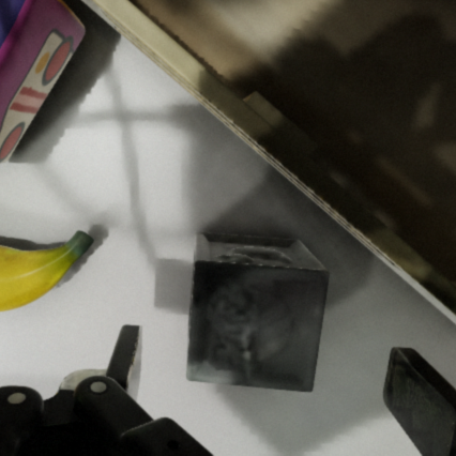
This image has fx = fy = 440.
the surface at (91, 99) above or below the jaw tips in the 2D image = above
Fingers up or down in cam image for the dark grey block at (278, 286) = up
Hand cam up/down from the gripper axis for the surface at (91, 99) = up
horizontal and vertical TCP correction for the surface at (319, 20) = 3.2 cm to the right and 12.7 cm up
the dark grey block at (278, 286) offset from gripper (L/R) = 1.1 cm to the right
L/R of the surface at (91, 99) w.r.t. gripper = left
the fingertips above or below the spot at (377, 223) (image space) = below
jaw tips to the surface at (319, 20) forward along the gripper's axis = 6.4 cm
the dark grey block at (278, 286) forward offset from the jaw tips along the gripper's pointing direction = 1.8 cm
